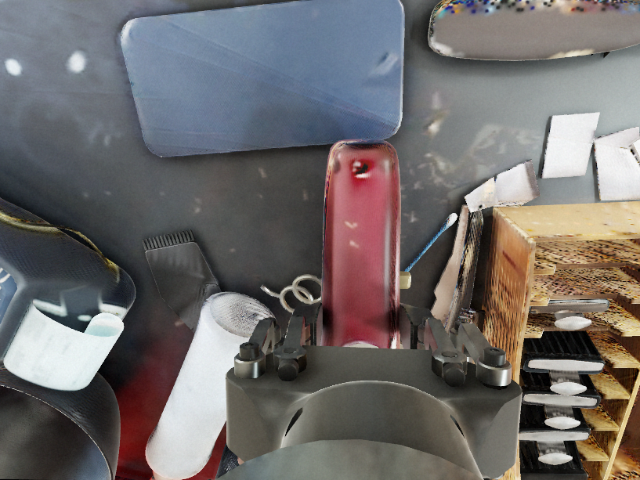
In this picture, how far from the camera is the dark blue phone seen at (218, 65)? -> 22.7cm
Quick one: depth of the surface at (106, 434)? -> 28.3cm
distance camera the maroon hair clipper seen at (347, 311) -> 20.8cm
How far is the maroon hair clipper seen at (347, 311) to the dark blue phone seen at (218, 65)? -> 15.8cm
